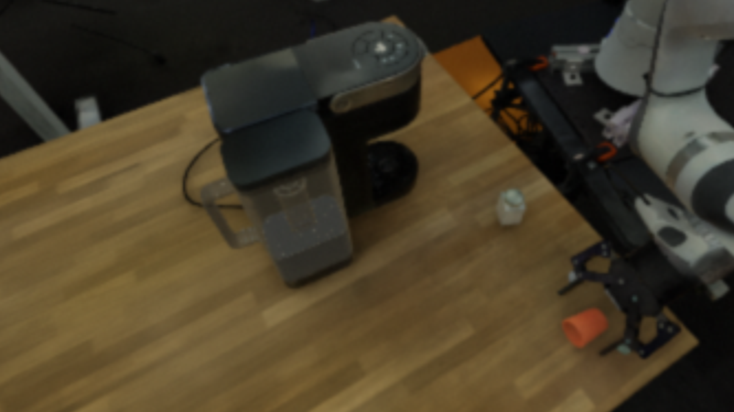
Which has the larger distance to the camera, the dark grey lid or the orange plastic cup?
The orange plastic cup

Along whichever side is longest, how long is the dark grey lid? No need to be exact. Say it as you would aloud.
Twelve centimetres

How far away from the viewer does the coffee machine sit? No need to be exact. Say it as you would aloud.
Sixty-two centimetres

